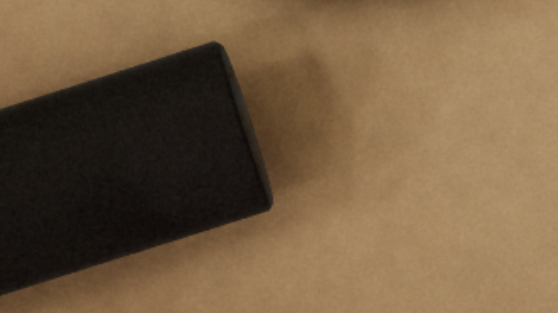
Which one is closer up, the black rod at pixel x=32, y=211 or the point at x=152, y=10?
The black rod at pixel x=32, y=211, I think.
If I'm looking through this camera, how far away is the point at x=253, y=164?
28.6 cm, roughly.
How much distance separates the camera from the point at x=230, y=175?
The camera is 28.5 cm from the point at x=230, y=175.
